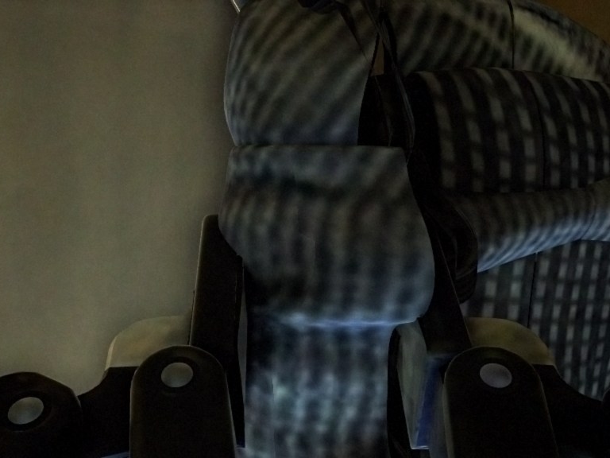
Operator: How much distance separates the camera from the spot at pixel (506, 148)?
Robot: ~143 mm
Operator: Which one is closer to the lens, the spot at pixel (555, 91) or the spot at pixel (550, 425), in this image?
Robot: The spot at pixel (550, 425)
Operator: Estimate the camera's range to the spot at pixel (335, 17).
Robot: ~125 mm
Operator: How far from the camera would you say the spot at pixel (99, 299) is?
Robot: ~135 mm
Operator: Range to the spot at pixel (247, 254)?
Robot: ~120 mm
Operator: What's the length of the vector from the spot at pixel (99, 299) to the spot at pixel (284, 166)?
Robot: ~45 mm
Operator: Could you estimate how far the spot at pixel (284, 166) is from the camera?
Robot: ~118 mm
